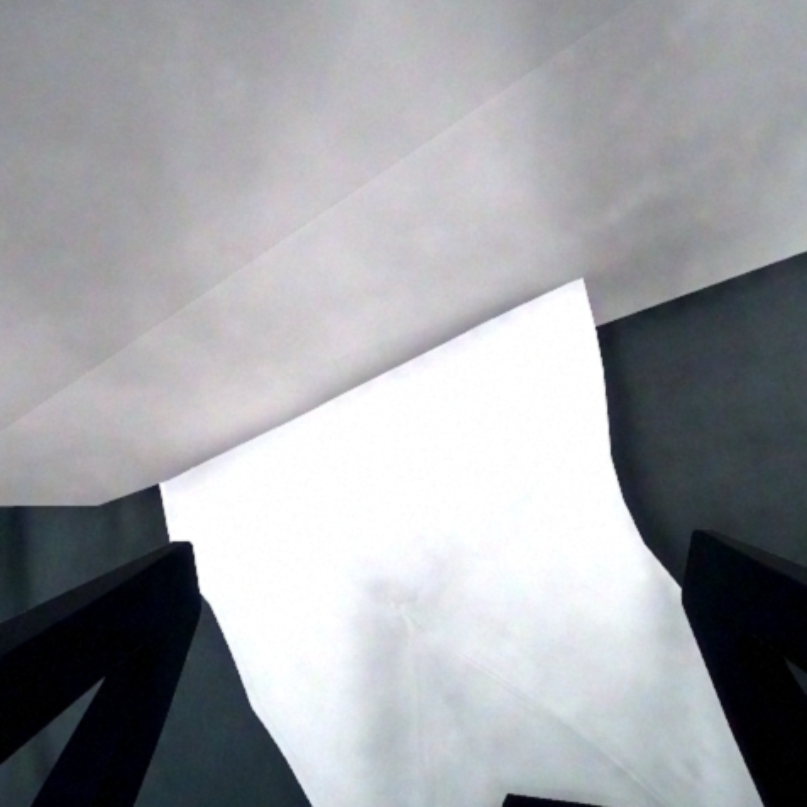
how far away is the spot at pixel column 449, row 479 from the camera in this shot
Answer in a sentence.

The range from the camera to the spot at pixel column 449, row 479 is 10.6 cm.

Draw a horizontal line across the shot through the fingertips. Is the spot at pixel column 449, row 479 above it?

Yes.

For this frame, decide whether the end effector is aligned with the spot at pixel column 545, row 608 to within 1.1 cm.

no

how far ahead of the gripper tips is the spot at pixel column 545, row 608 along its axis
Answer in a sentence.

Looking down the gripper's axis, the fingertips are behind the spot at pixel column 545, row 608 by 0.7 cm.

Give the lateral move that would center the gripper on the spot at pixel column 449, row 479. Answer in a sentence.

With respect to the gripper tips, the lateral displacement of the spot at pixel column 449, row 479 is 0.3 cm right.

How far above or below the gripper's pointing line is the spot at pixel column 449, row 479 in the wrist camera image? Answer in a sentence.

In the eye-in-hand camera, the up/down gap between the gripper's aim and the spot at pixel column 449, row 479 is 0.1 cm up.

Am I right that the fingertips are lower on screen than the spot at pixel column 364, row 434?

Yes.

